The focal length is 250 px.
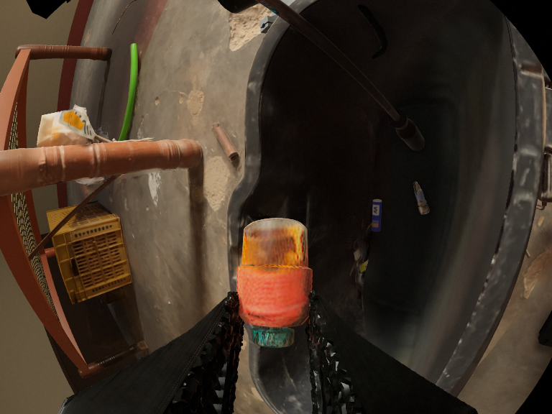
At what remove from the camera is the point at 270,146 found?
0.17 m

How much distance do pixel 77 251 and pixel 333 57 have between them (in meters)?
1.37

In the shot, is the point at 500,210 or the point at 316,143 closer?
the point at 500,210

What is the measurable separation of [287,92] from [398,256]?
33.6cm

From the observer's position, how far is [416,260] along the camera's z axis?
0.37m

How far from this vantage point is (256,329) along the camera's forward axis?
88 millimetres

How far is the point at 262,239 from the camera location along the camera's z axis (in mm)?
92

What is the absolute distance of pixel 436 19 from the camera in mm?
114

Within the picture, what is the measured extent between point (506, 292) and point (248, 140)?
0.18 meters

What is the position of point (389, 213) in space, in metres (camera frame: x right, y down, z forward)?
(0.185, 0.011, 0.385)

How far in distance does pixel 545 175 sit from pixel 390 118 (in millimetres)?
211

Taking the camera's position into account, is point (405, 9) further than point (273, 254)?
Yes

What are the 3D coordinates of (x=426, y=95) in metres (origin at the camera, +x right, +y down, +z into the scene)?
(0.219, -0.161, 0.297)

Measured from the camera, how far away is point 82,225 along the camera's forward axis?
103.3 cm

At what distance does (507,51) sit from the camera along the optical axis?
0.07 metres

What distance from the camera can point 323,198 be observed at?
0.819 feet

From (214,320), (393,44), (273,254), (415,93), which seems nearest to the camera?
(214,320)
